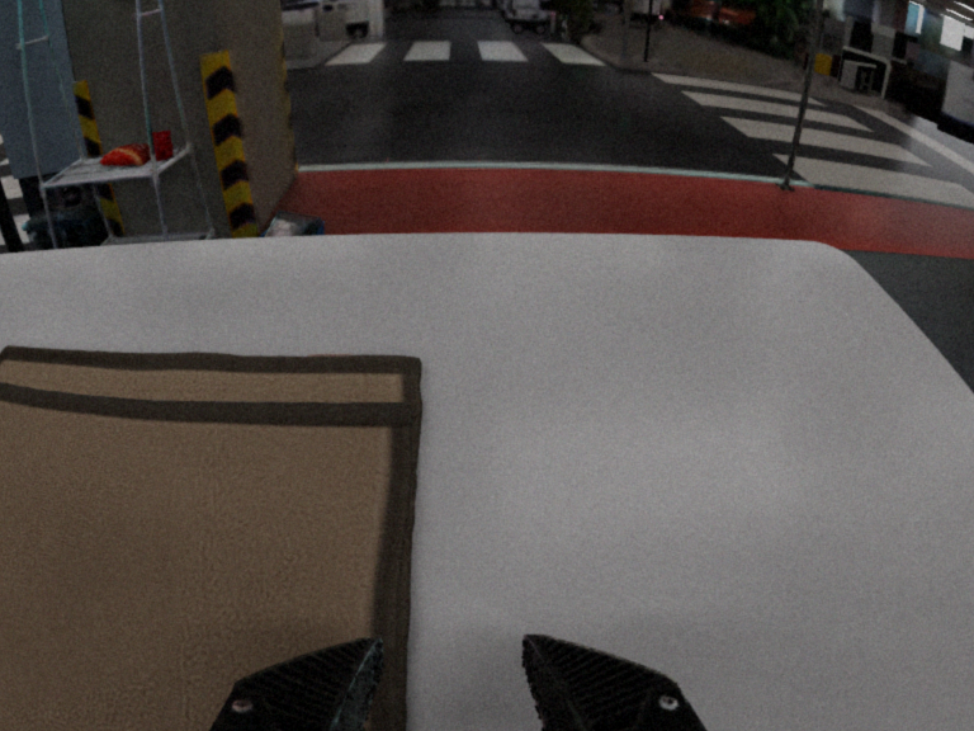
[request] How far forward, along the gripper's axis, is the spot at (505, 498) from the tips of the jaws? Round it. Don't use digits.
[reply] four inches
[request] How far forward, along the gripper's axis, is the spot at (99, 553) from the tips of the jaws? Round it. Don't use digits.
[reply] two inches
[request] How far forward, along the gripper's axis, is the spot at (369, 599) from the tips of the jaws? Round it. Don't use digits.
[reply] two inches
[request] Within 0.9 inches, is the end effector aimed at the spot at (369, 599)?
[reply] no
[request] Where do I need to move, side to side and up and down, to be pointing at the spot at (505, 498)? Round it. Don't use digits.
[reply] one inch to the right, one inch up
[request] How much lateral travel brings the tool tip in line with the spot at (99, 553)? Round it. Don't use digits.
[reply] seven inches to the left
